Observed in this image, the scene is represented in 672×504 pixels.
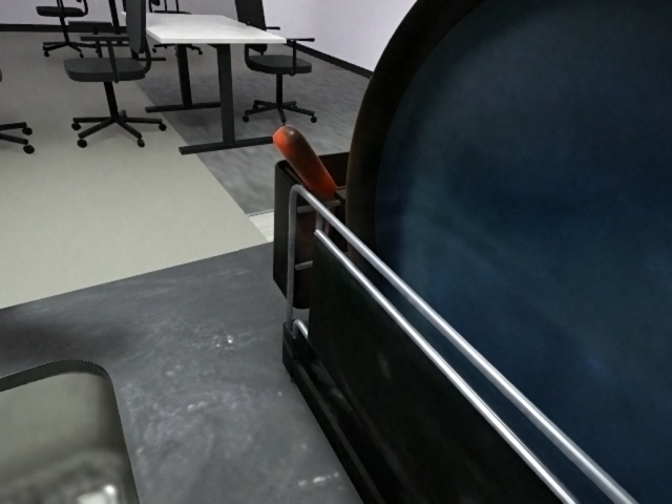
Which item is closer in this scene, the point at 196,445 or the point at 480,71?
the point at 480,71

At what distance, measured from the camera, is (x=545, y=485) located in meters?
0.124

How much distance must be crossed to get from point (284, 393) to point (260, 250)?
19.6 cm

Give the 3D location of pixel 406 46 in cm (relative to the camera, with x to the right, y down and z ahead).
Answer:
(2.8, -8.2, 16.6)

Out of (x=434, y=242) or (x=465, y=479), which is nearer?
(x=465, y=479)

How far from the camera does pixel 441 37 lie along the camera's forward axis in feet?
0.519

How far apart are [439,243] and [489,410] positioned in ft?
0.260

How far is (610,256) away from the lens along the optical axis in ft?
0.422

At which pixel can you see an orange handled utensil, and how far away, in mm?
(300, 161), 231 mm

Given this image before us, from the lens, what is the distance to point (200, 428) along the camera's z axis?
0.290 m

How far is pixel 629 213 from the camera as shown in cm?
12.1

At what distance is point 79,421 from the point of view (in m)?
0.368

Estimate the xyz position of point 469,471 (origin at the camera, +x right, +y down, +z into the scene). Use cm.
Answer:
(5.0, 8.2, 15.4)

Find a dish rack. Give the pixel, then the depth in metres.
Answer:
(363,347), 0.207 metres

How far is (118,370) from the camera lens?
12.79 inches

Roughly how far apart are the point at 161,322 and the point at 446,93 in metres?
0.311

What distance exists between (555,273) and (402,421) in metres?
0.095

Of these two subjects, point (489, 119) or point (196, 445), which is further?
point (196, 445)

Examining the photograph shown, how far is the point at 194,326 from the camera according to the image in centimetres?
37.0
